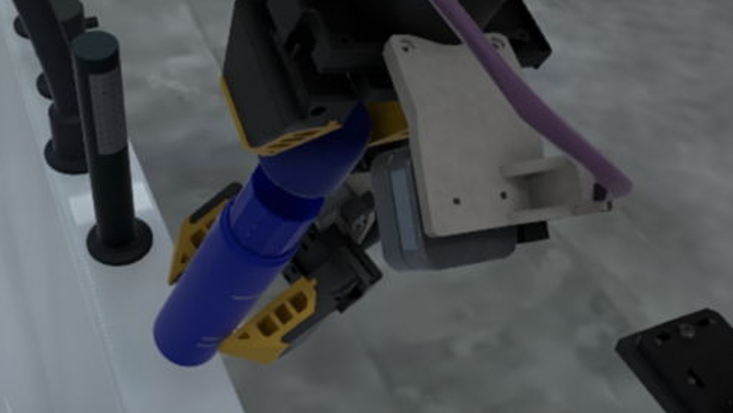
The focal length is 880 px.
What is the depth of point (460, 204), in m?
0.281
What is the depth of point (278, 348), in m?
0.507
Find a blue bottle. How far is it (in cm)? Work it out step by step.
Position in the image: (189, 316)
Opposite edges: (198, 248), (265, 290)
Size in pixels = √((265 - 198)² + (290 - 248)²) = 79 px
True size ≈ 4.3 cm
Distance = focal length × true size / size in pixels = 880 × 4.3 / 79 = 47.9 cm
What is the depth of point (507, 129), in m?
0.296
